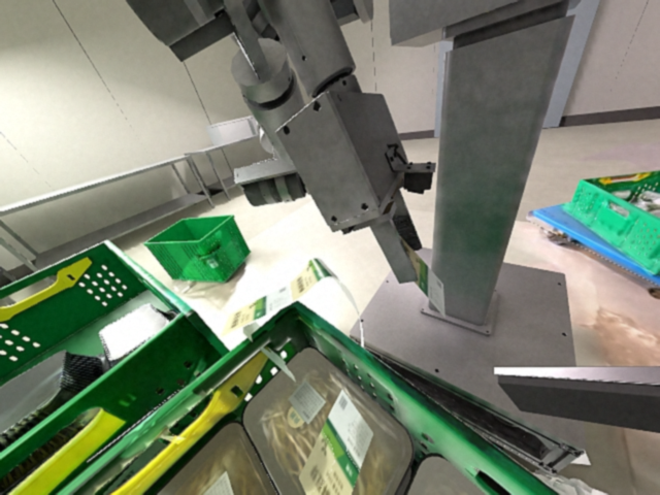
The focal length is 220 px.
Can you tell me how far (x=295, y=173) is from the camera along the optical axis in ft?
1.404

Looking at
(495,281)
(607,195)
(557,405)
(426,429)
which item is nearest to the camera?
(557,405)

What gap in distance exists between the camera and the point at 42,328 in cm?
60.7

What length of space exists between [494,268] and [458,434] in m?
0.452

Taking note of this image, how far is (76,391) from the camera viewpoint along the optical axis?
0.993ft

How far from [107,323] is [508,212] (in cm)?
109.3

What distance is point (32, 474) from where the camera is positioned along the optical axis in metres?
0.236

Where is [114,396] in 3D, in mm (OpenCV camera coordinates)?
(-274, 190, 280)

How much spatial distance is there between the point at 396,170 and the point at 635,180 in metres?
1.943

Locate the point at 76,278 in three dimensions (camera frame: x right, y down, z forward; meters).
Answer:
(-0.731, 0.091, 0.634)

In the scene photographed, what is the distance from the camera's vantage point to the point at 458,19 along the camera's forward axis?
12.71 inches

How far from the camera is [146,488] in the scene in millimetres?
226

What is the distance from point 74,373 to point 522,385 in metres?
0.540

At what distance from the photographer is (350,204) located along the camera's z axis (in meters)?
0.157

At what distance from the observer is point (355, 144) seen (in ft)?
0.470

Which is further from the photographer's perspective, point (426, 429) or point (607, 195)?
point (607, 195)

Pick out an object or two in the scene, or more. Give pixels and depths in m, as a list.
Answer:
- tall green crate [222, 241]: 1.763 m
- blue platform trolley [556, 217]: 1.363 m

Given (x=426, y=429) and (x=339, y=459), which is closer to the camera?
(x=426, y=429)
